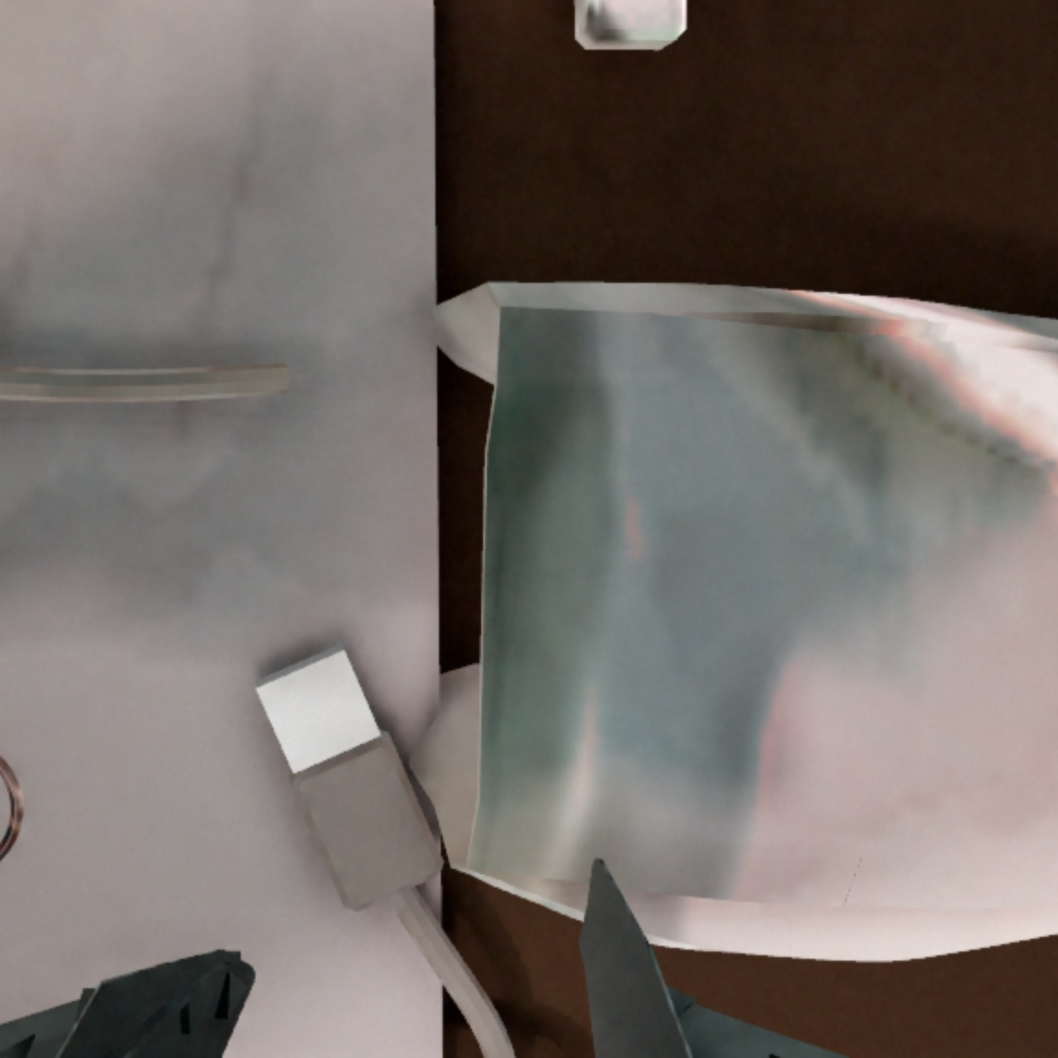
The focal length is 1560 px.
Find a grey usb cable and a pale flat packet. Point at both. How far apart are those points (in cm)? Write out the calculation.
Grey usb cable: at (333, 774), depth ~ 19.6 cm
Pale flat packet: at (862, 605), depth ~ 15.8 cm
Gap in the image plane ~ 6.1 cm
Depth gap = 19.6 - 15.8 = 3.8 cm
Distance = sqrt(gap in the image plane**2 + depth gap**2) = sqrt(6.1**2 + 3.8**2) = 7.2 cm
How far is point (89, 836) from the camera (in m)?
0.200
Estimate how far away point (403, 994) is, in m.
0.210
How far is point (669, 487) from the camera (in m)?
0.157
